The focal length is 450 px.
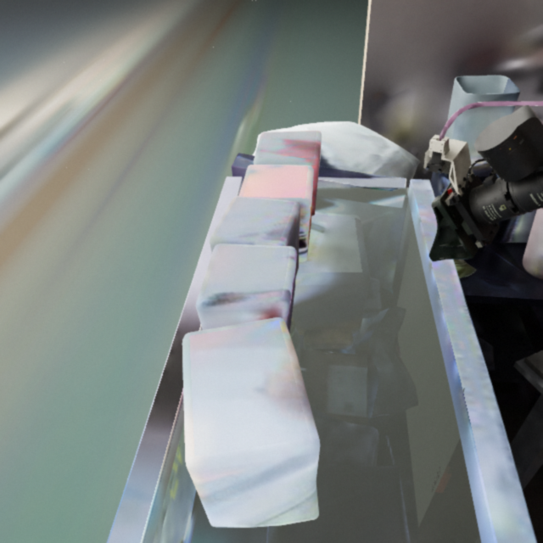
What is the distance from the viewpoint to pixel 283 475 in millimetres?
442

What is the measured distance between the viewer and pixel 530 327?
193.7 cm

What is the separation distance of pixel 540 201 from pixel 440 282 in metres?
0.24

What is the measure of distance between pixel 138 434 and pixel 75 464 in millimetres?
279

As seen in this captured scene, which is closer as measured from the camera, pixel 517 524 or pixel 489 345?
pixel 517 524

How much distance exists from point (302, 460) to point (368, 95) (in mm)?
1469

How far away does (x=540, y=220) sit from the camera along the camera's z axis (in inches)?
47.20

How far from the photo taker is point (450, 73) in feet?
5.04

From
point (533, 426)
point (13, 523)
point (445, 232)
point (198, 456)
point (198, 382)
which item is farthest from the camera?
point (13, 523)

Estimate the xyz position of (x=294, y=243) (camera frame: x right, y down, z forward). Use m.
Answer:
(0.038, -0.045, 0.731)

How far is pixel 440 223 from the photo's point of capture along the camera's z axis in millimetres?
648

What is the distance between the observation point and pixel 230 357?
498mm

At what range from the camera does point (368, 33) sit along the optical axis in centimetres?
148.0

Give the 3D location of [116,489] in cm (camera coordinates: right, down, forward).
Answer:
(-64.3, 90.4, 187.1)

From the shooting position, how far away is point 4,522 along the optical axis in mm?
1793

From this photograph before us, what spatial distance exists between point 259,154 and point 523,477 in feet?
2.91

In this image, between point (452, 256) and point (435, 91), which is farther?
point (435, 91)

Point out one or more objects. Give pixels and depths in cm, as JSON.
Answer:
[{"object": "white rounded block", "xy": [272, 454], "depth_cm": 41.9}]
